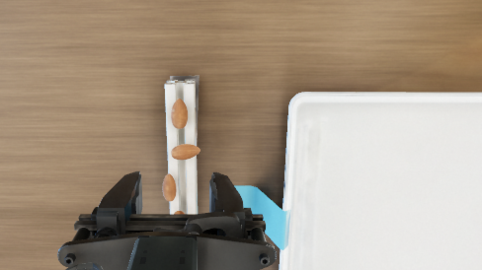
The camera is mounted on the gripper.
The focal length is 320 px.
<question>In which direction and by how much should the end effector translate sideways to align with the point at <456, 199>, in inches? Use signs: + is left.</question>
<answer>-8.4</answer>
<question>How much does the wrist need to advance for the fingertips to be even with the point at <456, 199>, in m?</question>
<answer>0.032</answer>
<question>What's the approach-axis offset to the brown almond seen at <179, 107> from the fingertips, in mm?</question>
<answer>10</answer>
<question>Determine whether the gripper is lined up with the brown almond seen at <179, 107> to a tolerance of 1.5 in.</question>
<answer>No.</answer>
